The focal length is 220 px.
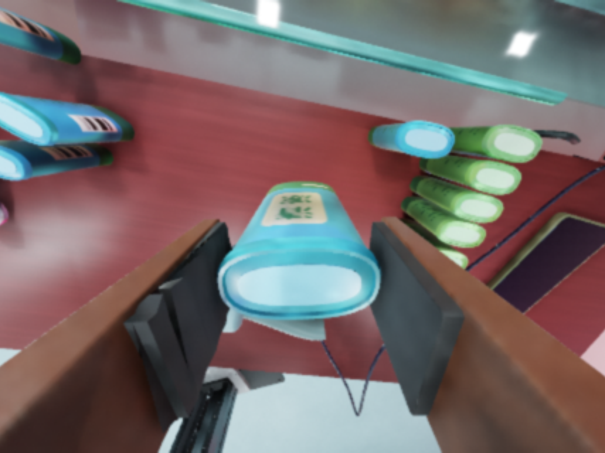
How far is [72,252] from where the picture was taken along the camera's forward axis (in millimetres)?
272

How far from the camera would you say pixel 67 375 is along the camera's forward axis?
24 millimetres

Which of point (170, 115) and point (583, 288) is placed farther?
point (583, 288)

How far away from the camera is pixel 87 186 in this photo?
0.240 m

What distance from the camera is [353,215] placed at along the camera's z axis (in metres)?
0.250

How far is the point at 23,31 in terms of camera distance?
0.155 metres

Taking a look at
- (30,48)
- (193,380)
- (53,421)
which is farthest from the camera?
(30,48)

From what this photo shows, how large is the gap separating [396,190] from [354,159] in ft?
0.194

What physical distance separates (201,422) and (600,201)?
3.594ft

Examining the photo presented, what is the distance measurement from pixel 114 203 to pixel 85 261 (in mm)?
96

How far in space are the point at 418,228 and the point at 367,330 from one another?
0.604ft

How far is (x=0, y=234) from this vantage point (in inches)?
10.36

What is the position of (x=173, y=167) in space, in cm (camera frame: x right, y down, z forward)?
(-13.4, -6.2, 23.1)

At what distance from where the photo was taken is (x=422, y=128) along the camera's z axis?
14.3 cm

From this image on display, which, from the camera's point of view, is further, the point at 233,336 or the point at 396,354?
the point at 233,336

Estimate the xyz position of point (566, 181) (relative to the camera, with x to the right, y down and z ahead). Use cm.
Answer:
(29.3, -5.0, 23.2)

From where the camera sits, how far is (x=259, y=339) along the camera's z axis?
33.0 centimetres
